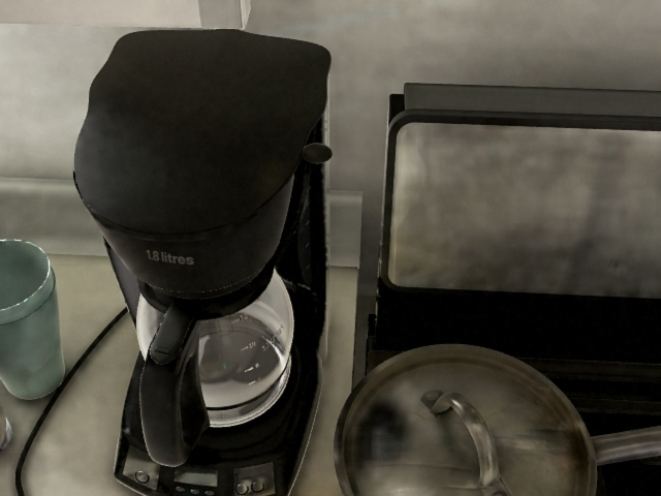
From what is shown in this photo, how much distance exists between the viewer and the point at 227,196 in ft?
1.653

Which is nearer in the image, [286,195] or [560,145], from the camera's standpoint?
[286,195]

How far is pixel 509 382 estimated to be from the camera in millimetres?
630

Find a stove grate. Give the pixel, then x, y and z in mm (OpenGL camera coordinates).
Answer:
(587, 369), at (243, -115, -732)

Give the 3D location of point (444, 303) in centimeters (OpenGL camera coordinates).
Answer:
(11.1, -5.4, -75.0)

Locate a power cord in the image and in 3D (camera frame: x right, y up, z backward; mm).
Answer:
(92, 347), at (-244, -102, -790)

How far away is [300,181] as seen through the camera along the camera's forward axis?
578mm

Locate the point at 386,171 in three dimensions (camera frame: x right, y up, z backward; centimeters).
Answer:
(4.6, 6.3, -63.3)

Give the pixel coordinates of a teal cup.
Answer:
(37, 357)

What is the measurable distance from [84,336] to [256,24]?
36.7 centimetres

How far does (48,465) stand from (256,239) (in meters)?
0.342

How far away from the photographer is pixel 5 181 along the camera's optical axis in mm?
851

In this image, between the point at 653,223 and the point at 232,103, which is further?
the point at 653,223

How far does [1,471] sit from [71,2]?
1.707 feet

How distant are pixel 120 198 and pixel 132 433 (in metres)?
0.262

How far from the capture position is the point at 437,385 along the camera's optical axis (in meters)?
0.621

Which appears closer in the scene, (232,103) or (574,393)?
(232,103)

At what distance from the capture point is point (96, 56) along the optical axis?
73.5cm

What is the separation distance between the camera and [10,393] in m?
0.749

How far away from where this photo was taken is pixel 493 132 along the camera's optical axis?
607mm
